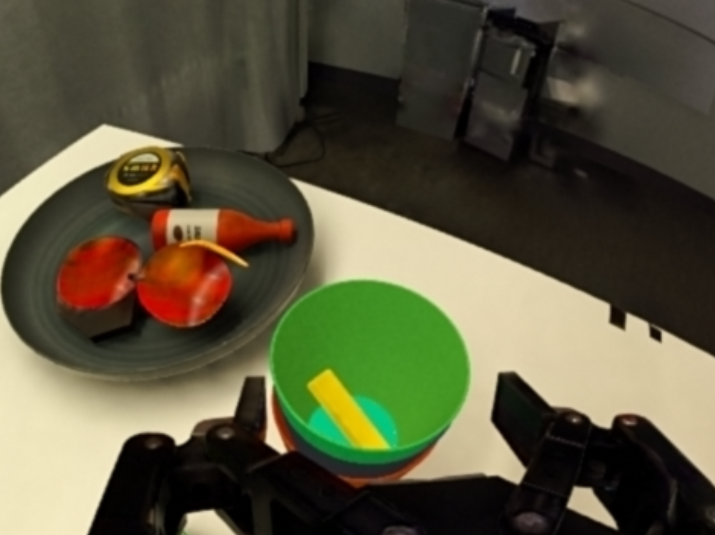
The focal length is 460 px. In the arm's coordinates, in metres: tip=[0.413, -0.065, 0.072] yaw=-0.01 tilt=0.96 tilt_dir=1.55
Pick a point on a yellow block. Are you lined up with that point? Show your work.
Yellow block: at (321, 385)
Spot straight below the gripper: (363, 434)
Error right in the picture ≈ -0.020 m
Error up in the picture ≈ 0.020 m
Picture right, in the arm's axes = (cos(yaw), sin(yaw)) = (cos(-0.01), sin(-0.01)) = (1.000, -0.010)
Picture up, in the arm's axes = (-sin(yaw), cos(yaw)) = (0.010, 1.000)
Move = error right × picture right + error up × picture up = -0.020 × (1.000, -0.010) + 0.020 × (0.010, 1.000) = (-0.020, 0.020) m
New position = tip + move = (0.413, -0.065) + (-0.020, 0.020) = (0.393, -0.045) m
Length of the move = √((-0.020)² + 0.020²) = 0.028 m
Lined up (within 0.02 m)? 0.028 ≥ 0.02, so no
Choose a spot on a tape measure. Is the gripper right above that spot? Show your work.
Tape measure: at (157, 181)
Spot straight below the gripper: (363, 434)
Error right in the picture ≈ -0.148 m
Error up in the picture ≈ 0.214 m
Picture right, in the arm's axes = (cos(yaw), sin(yaw)) = (cos(-0.01), sin(-0.01)) = (1.000, -0.010)
Picture up, in the arm's axes = (-sin(yaw), cos(yaw)) = (0.010, 1.000)
Move = error right × picture right + error up × picture up = -0.148 × (1.000, -0.010) + 0.214 × (0.010, 1.000) = (-0.146, 0.215) m
New position = tip + move = (0.413, -0.065) + (-0.146, 0.215) = (0.267, 0.150) m
Length of the move = √((-0.146)² + 0.215²) = 0.260 m
Lined up (within 0.02 m)? 0.260 ≥ 0.02, so no
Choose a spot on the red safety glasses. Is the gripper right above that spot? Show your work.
Red safety glasses: at (85, 301)
Spot straight below the gripper: (363, 434)
Error right in the picture ≈ -0.183 m
Error up in the picture ≈ 0.105 m
Picture right, in the arm's axes = (cos(yaw), sin(yaw)) = (cos(-0.01), sin(-0.01)) = (1.000, -0.010)
Picture up, in the arm's axes = (-sin(yaw), cos(yaw)) = (0.010, 1.000)
Move = error right × picture right + error up × picture up = -0.183 × (1.000, -0.010) + 0.105 × (0.010, 1.000) = (-0.182, 0.107) m
New position = tip + move = (0.413, -0.065) + (-0.182, 0.107) = (0.231, 0.042) m
Length of the move = √((-0.182)² + 0.107²) = 0.211 m
Lined up (within 0.02 m)? 0.211 ≥ 0.02, so no
